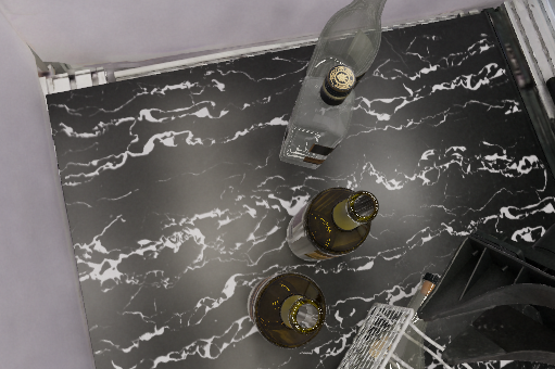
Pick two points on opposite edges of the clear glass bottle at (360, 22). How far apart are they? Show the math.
Real size ≈ 6.4 cm
Edges: (334, 13), (381, 30)
Size in pixels = √((381 − 334)² + (30 − 13)²) = 50 px
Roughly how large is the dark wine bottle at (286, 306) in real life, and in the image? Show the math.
Real size ≈ 7.4 cm
Edges: (271, 275), (306, 344)
Size in pixels = √((306 − 271)² + (344 − 275)²) = 77 px
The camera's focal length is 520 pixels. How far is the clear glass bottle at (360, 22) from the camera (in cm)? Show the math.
Distance from the camera = focal length × real size ÷ size in pixels = 520 × 6.4 ÷ 50 = 66.6 cm
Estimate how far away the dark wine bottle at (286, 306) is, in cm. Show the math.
Distance from the camera = focal length × real size ÷ size in pixels = 520 × 7.4 ÷ 77 = 50.0 cm
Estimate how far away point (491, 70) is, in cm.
88.0
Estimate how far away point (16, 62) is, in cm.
61.6
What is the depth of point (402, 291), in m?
0.735
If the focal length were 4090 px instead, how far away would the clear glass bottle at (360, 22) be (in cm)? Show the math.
Distance from the camera = focal length × real size ÷ size in pixels = 4090 × 6.4 ÷ 50 = 523.5 cm
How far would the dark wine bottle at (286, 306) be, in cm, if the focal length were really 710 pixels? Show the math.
Distance from the camera = focal length × real size ÷ size in pixels = 710 × 7.4 ÷ 77 = 68.2 cm
